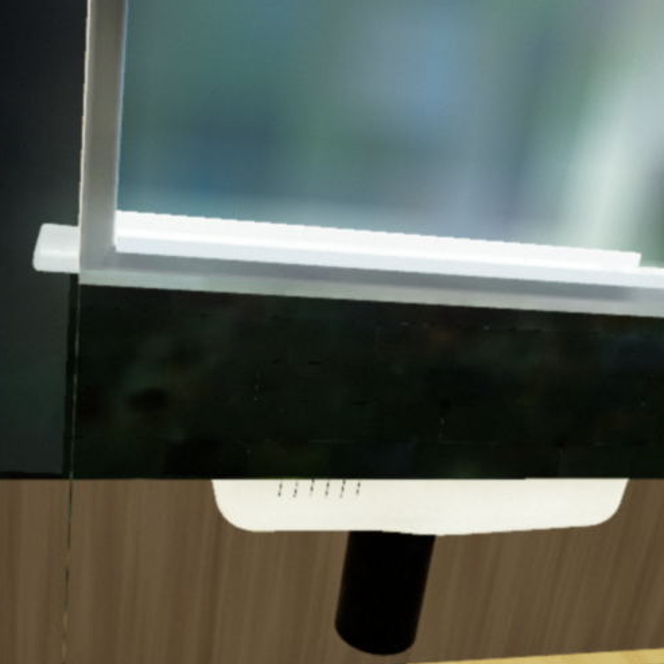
[request] What's the camera's distance to the spot at (492, 515)? Report lengths in feet.
[reply] 4.4 feet
[request] Is the spot at (58, 477) nearer the camera than the spot at (341, 617), or is it the reverse?
[reply] the spot at (58, 477)
[request] Please report the distance between the lens and the spot at (404, 519). Report lengths in feet.
[reply] 4.3 feet
[request] How far back from the lens is the spot at (575, 486)? Report lengths in feet.
[reply] 4.5 feet
[request] Is the spot at (403, 578) less than 10 feet away from where the picture was taken? Yes or no?
[reply] yes
[request] How far is the spot at (389, 636) from where the picture was taken? Report lengths in feet.
[reply] 4.9 feet
[request] Based on this photo, what's the distance between the spot at (492, 515) and the spot at (575, 486)? Report lengths in feet.
[reply] 0.5 feet
